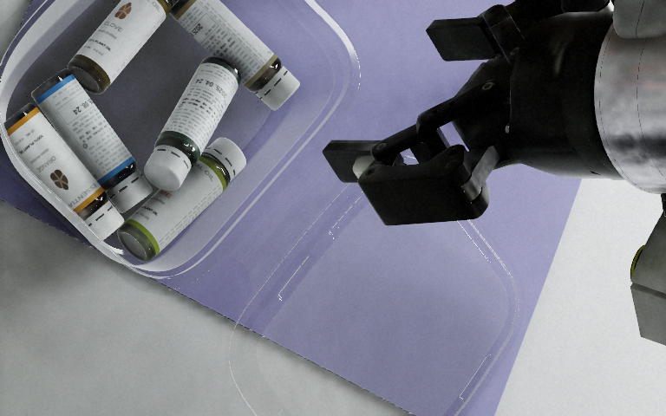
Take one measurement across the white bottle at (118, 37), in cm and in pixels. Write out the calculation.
Actual size ≈ 2.4 cm
Endpoints: (101, 23), (136, 52)
Size in pixels = sqrt((136 - 101)^2 + (52 - 23)^2) = 45 px
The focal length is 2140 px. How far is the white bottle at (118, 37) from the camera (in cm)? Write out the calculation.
Depth = focal length * actual size / size in pixels = 2140 * 2.4 / 45 = 114.1 cm
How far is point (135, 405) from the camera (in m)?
1.104
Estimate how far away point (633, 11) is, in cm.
89.5
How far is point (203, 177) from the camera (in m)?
1.111
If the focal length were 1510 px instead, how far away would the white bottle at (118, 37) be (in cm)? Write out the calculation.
Depth = focal length * actual size / size in pixels = 1510 * 2.4 / 45 = 80.5 cm
